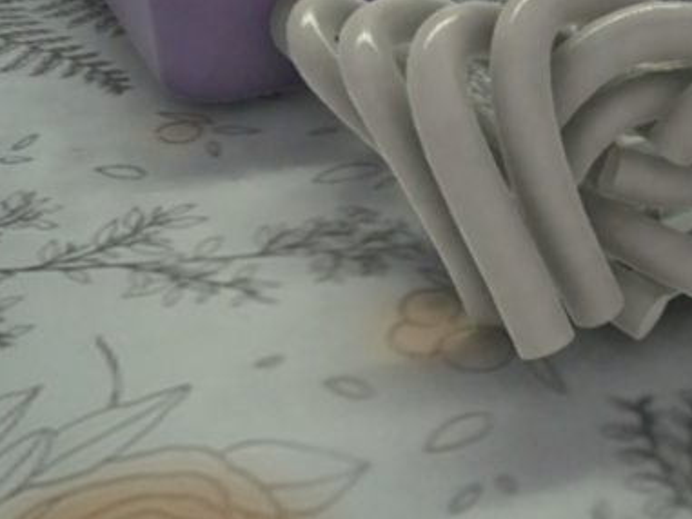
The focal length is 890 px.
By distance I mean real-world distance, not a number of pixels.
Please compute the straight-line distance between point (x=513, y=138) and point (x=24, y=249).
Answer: A straight line from point (x=513, y=138) to point (x=24, y=249) would be 73 millimeters long.
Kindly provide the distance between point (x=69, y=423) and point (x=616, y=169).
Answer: As the crow flies, point (x=69, y=423) to point (x=616, y=169) is 71 millimeters.
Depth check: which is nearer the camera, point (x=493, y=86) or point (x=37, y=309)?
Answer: Of point (x=493, y=86) and point (x=37, y=309), the one in front from the camera's view is point (x=493, y=86).
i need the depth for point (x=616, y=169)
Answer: The distance between the camera and point (x=616, y=169) comes out to 108 millimeters.
